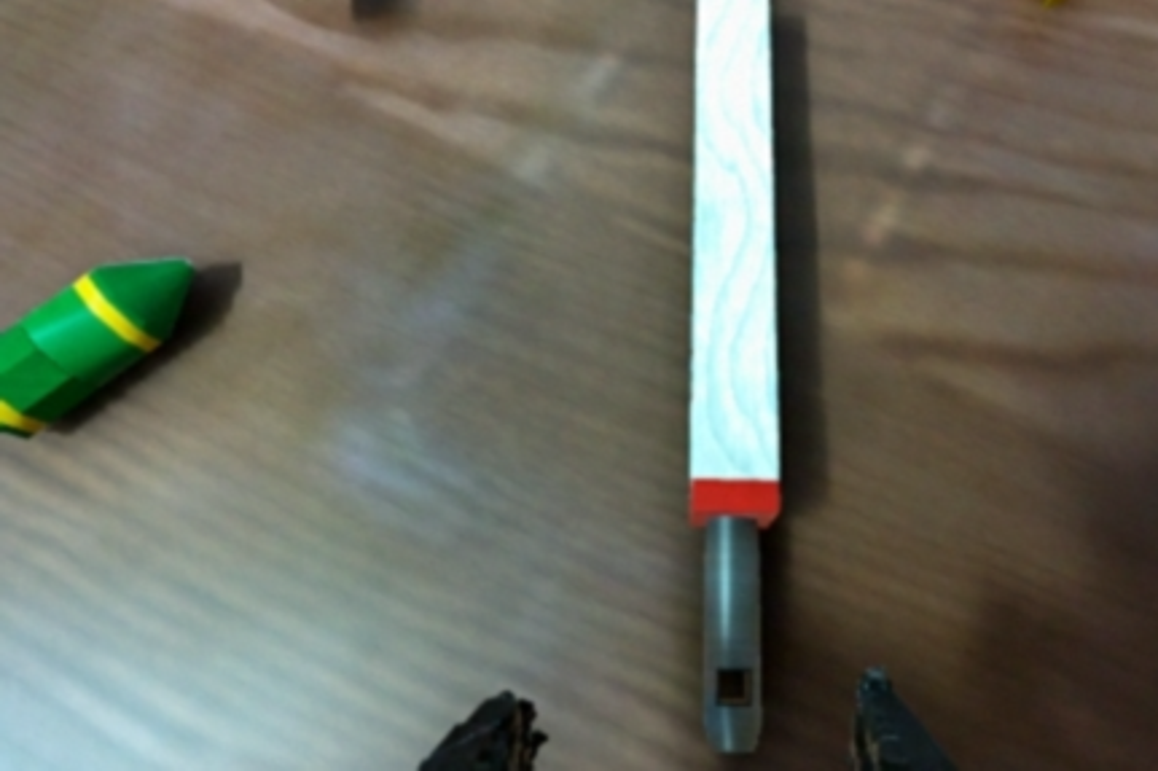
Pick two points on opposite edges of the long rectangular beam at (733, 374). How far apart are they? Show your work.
Real size ~ 1.6 cm
Edges: (693, 374), (776, 374)
Apparent size = 776 - 693 = 83 px
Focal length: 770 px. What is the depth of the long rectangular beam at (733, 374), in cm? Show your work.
Depth = focal length * real size / apparent size = 770 * 1.6 / 83 = 14.8 cm
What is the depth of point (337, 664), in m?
0.148
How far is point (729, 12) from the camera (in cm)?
17.3
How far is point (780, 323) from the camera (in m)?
0.172
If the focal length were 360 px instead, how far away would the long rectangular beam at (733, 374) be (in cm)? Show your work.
Depth = focal length * real size / apparent size = 360 * 1.6 / 83 = 6.9 cm
